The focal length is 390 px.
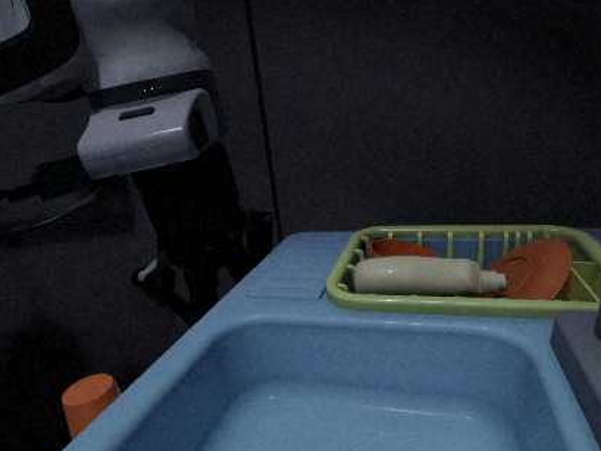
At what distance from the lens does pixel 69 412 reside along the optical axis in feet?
0.815

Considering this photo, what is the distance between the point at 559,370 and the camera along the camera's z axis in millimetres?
156

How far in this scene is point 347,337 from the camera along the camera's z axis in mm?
222

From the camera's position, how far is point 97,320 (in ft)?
3.314

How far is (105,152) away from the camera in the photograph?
0.231m

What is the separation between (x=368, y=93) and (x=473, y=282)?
0.689 meters

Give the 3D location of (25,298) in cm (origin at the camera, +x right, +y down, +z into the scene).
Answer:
(-66.1, 19.1, 99.7)

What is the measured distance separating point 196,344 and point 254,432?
64 mm

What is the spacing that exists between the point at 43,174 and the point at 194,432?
228 mm

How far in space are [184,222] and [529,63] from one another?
0.842 m

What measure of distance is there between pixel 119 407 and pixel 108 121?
0.167 meters

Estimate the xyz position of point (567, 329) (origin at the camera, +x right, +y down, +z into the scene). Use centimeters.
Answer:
(11.8, 4.7, 16.0)

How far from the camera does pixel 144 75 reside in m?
0.260

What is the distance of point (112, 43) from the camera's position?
0.256m

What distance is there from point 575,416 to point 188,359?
174mm

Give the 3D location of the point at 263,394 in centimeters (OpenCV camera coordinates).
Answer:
(-2.1, 11.1, 24.6)

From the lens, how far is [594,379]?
129 mm

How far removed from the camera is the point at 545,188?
88.9cm
